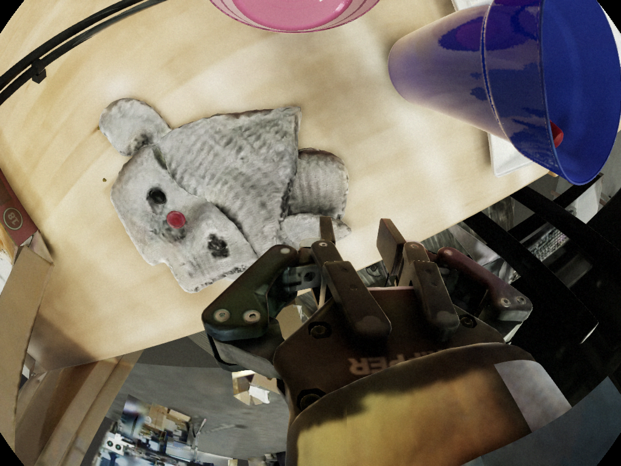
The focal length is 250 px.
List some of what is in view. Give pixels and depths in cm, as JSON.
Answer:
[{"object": "grey knitted animal", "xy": [201, 193], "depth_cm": 19.5}]

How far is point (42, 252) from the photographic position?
188mm

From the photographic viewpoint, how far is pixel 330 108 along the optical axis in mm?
179

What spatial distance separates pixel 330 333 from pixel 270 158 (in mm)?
145

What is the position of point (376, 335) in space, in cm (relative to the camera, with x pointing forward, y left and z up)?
(6.6, -1.9, -2.9)

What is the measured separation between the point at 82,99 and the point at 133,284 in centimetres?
20.6

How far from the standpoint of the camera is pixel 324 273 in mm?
100

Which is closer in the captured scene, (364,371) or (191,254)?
(364,371)

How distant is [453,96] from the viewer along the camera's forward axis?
0.100 metres

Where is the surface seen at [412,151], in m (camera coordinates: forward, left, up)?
(0.204, -0.089, 0.071)

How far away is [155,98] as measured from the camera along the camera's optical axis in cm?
15.5

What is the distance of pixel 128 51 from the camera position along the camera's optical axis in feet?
0.422

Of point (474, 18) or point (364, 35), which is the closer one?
point (474, 18)

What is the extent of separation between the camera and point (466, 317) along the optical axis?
81 mm

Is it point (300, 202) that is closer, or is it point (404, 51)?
point (404, 51)

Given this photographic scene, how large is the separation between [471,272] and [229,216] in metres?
0.183

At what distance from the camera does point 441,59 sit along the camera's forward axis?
0.304 ft

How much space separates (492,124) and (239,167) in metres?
0.171
